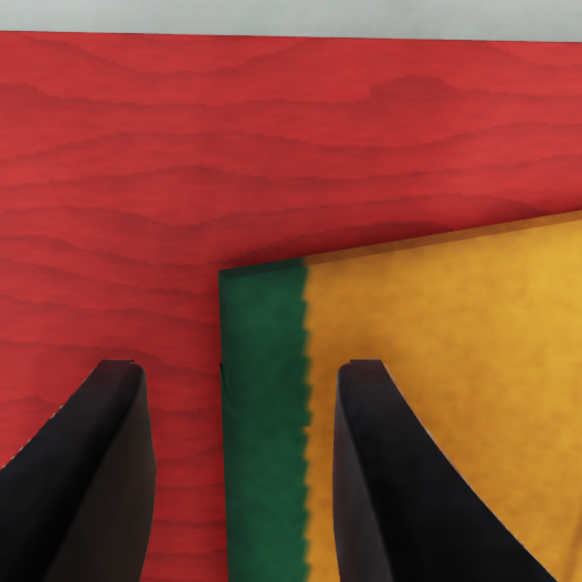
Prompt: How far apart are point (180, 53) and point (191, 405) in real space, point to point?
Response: Roughly 58 millimeters.

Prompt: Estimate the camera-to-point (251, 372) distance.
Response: Roughly 114 millimeters.

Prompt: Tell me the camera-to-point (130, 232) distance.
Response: Roughly 111 millimeters.

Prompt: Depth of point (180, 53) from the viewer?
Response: Roughly 105 millimeters.

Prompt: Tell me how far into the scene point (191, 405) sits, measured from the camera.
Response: Roughly 119 millimeters.

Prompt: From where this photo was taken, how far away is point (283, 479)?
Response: Roughly 120 millimeters.

